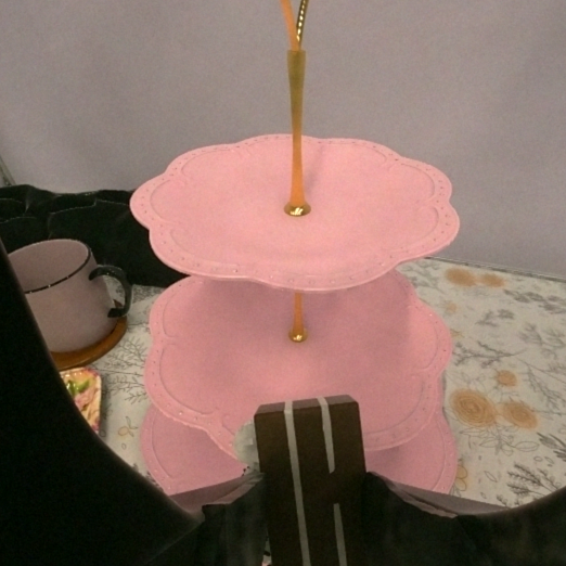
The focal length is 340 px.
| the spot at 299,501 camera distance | 97 mm. |
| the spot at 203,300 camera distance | 261 mm. |
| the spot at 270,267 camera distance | 130 mm. |
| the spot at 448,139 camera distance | 422 mm. |
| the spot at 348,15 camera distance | 386 mm. |
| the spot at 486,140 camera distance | 408 mm. |
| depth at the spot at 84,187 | 699 mm. |
